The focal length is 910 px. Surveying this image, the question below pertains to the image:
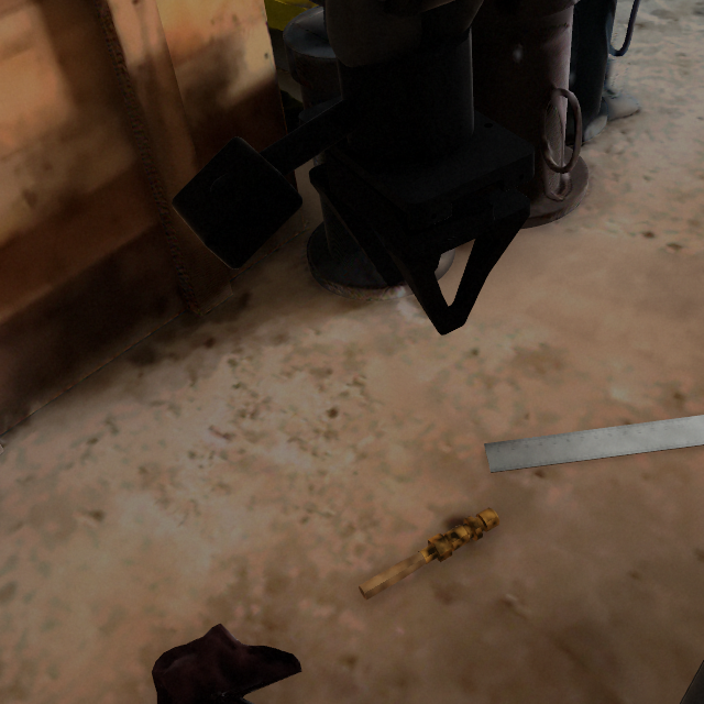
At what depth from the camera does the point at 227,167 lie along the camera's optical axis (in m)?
0.377

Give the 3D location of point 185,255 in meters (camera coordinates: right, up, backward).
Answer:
(-0.145, 0.084, -0.794)

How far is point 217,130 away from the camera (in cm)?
78.4

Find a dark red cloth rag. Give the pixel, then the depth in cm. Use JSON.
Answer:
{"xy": [175, 680], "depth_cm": 53.7}

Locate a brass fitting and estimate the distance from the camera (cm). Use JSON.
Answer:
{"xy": [437, 543], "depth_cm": 61.6}

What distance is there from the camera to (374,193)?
397mm

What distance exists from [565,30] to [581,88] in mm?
181

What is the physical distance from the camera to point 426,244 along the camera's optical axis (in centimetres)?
38.7

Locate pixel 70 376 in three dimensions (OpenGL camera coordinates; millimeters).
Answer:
(-242, -21, -785)

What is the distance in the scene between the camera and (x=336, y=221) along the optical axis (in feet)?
2.688

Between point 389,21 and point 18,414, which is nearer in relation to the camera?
point 389,21

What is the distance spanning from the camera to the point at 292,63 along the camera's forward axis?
2.429ft

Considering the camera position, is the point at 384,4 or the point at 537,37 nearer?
the point at 384,4

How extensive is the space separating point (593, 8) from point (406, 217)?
62.1 centimetres

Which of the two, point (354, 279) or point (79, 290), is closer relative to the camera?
point (79, 290)

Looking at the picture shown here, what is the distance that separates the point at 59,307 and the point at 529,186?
0.448 meters

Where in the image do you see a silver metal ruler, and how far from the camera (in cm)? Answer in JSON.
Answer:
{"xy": [584, 450], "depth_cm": 67.6}

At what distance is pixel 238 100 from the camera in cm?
78.7

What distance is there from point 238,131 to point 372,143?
0.441 meters

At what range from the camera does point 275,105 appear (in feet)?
2.690
